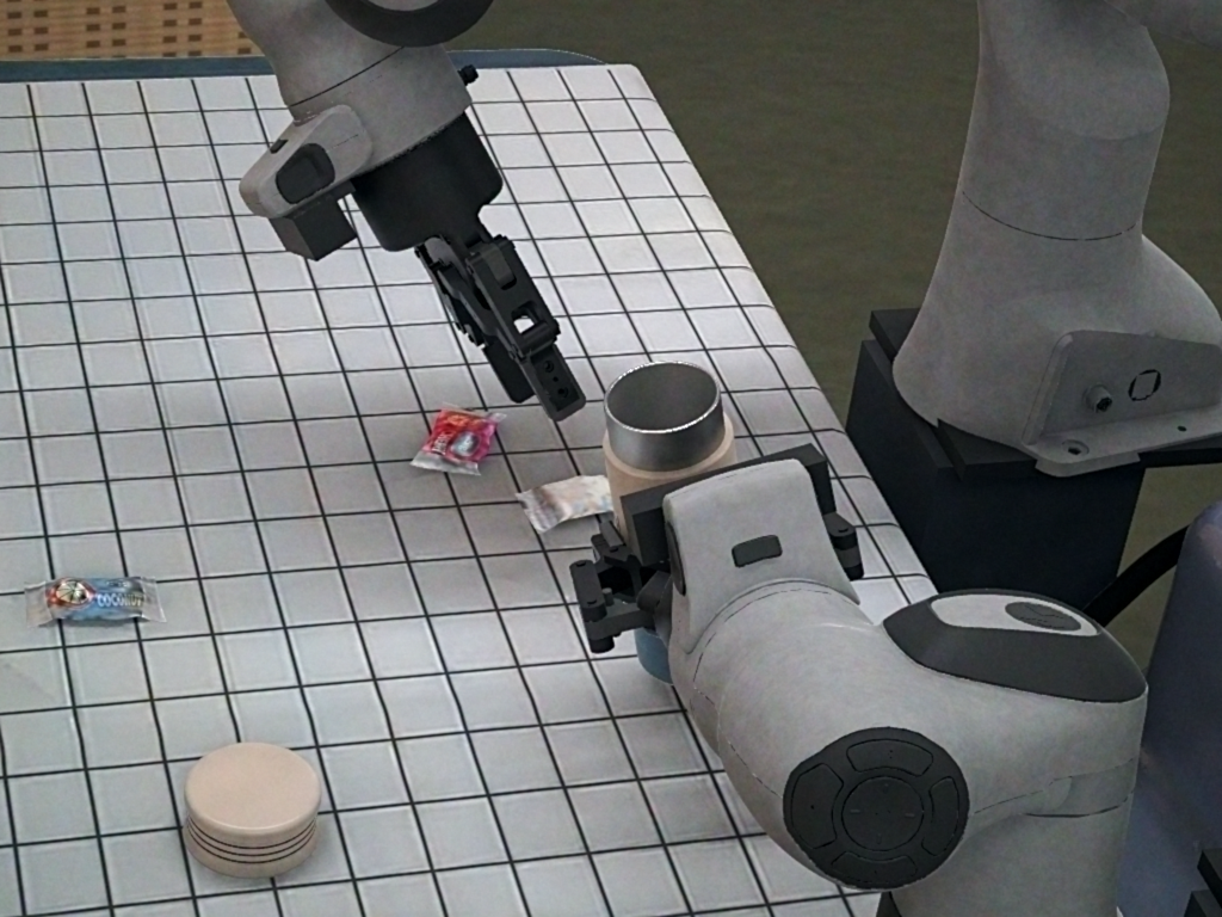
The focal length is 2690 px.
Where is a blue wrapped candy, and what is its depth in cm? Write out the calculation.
Pixel: (68, 596)
Edge pixels: (25, 603), (158, 597)
Apparent size = √((158 - 25)² + (603 - 597)²) = 133 px
Real size ≈ 6.9 cm
Distance from the camera = focal length · real size / apparent size = 2690 · 6.9 / 133 = 139.6 cm
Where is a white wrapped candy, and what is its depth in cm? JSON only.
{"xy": [551, 505], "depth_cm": 152.0}
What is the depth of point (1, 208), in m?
1.73
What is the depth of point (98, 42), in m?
2.50
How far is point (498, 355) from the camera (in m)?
1.50
